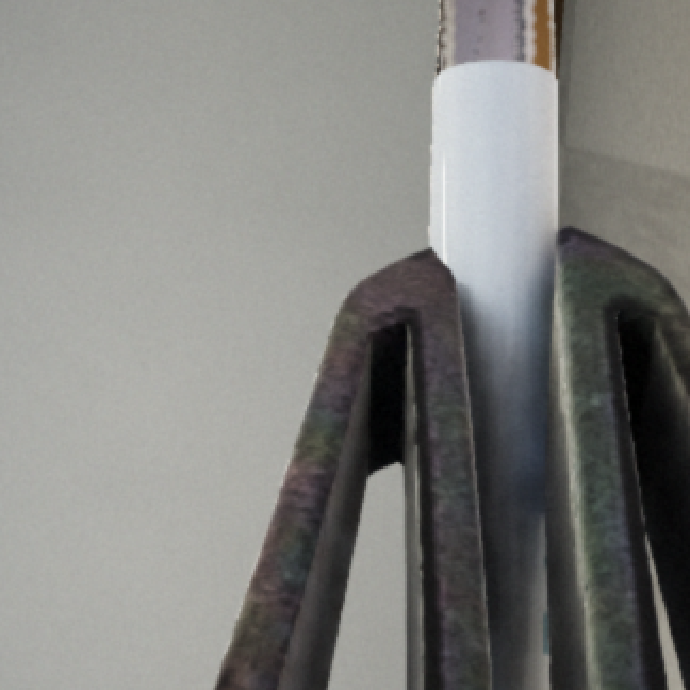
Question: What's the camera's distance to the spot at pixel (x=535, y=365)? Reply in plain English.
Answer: Somewhere near 11.7 centimetres.

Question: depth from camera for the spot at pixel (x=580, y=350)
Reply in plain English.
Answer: Estimated at 10.8 centimetres.

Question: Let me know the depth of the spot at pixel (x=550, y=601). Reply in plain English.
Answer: About 10.8 centimetres.

